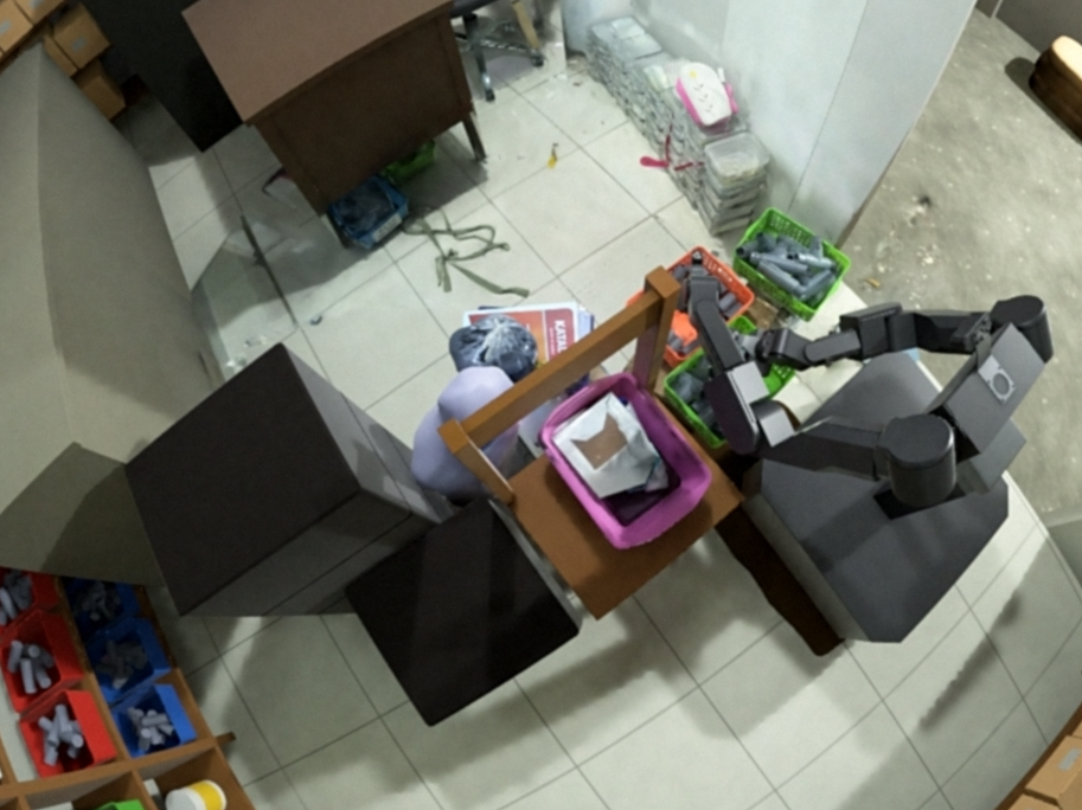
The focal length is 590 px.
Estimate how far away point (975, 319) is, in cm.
76.6
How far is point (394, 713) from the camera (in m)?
1.489
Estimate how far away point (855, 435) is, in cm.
88.8
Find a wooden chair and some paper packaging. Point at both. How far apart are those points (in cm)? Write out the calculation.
Wooden chair: at (576, 533), depth ≈ 121.9 cm
Paper packaging: at (602, 452), depth ≈ 118.8 cm
Offset in the image plane ≈ 18.3 cm
Depth offset = 121.9 − 118.8 = 3.1 cm
Total distance = √(offset in the image plane² + depth offset²) = √(18.3² + 3.1²) = 18.6 cm
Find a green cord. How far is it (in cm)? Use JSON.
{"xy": [518, 291], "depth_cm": 186.7}
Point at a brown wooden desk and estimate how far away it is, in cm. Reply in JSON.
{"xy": [341, 10], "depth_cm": 147.1}
